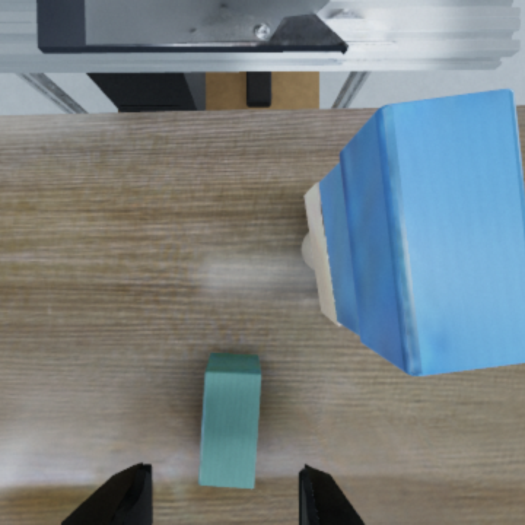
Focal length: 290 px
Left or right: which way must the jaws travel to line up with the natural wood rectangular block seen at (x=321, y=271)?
Right.

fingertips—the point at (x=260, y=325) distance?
9.2 cm.

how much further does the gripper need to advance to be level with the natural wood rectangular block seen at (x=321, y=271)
3.4 cm.

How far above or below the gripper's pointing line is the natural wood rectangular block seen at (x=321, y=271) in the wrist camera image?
Up by 7.8 cm.

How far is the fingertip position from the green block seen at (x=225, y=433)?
5.2 cm.

